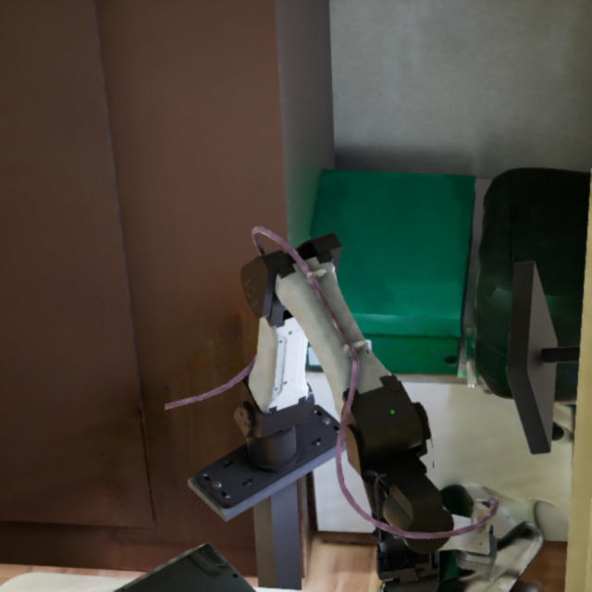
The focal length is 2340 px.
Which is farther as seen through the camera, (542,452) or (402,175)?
(402,175)

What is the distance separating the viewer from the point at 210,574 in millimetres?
2832

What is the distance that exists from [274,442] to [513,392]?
0.388 m

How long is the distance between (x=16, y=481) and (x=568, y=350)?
1.209 m

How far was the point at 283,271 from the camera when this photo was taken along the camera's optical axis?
8.459 feet

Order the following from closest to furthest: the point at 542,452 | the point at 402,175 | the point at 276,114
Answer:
the point at 542,452 < the point at 276,114 < the point at 402,175

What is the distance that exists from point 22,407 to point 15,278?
0.263m

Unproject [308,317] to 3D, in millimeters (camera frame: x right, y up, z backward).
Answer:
(14, -24, -2561)

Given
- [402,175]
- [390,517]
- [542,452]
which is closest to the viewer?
[390,517]

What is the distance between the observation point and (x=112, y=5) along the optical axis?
3.025 meters

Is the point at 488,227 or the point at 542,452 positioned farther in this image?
the point at 488,227

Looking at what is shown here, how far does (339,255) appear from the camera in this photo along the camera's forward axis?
261.6 cm

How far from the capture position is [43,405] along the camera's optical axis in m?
3.525

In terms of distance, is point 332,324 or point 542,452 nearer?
point 332,324

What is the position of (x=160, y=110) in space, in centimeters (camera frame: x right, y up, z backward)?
(-18.2, 24.9, -313.4)

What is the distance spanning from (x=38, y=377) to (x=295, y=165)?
0.522m

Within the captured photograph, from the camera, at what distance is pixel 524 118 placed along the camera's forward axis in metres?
3.746

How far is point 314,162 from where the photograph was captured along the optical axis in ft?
11.658

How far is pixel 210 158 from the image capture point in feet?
10.438

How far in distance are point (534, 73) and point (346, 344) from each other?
1267 millimetres

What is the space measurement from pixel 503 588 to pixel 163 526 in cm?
57.5

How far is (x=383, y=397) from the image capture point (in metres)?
2.504

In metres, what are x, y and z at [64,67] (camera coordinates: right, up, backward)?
(-0.306, 0.301, -3.086)
